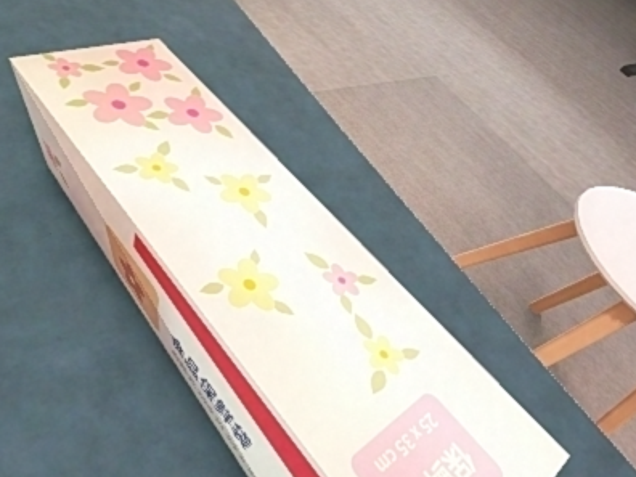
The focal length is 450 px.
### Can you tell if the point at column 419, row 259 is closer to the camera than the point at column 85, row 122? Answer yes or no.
no

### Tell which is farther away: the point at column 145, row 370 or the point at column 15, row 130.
the point at column 15, row 130

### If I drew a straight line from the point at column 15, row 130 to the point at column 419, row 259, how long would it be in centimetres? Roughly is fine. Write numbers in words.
nineteen centimetres

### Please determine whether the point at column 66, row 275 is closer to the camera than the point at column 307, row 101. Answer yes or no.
yes

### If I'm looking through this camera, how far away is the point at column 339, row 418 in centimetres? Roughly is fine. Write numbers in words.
eleven centimetres

